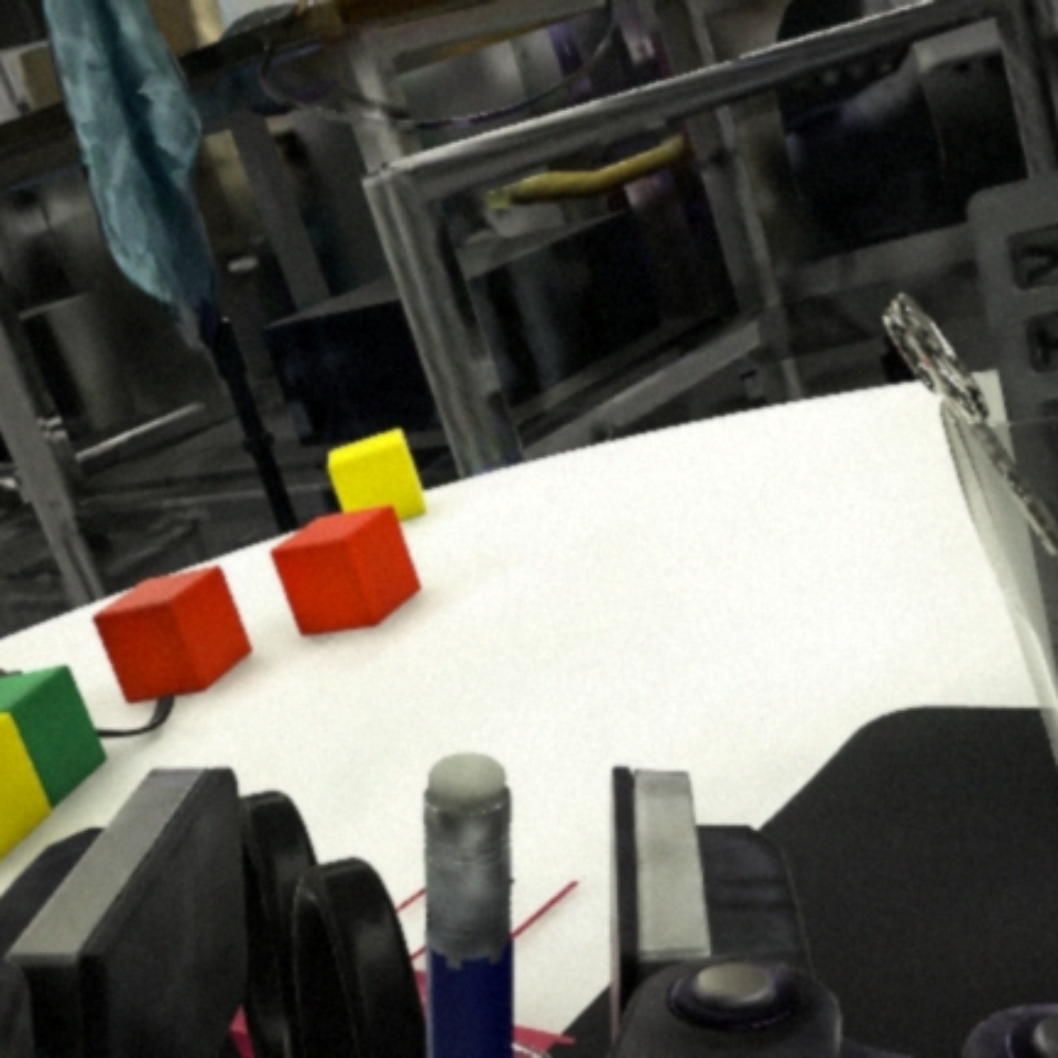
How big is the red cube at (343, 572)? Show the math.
Physical span ≈ 6.8 cm
Endpoints: (284, 593), (408, 550)
Span in the image = √((408 − 284)² + (593 − 550)²) = 131 px
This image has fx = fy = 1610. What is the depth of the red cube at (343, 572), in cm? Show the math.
Depth = focal length × physical span ÷ span in the image = 1610 × 6.8 ÷ 131 = 83.6 cm
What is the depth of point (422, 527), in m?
0.99
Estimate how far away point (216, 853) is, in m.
0.13
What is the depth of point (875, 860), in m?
0.45
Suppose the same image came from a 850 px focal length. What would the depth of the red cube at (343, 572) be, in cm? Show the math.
Depth = focal length × physical span ÷ span in the image = 850 × 6.8 ÷ 131 = 44.1 cm
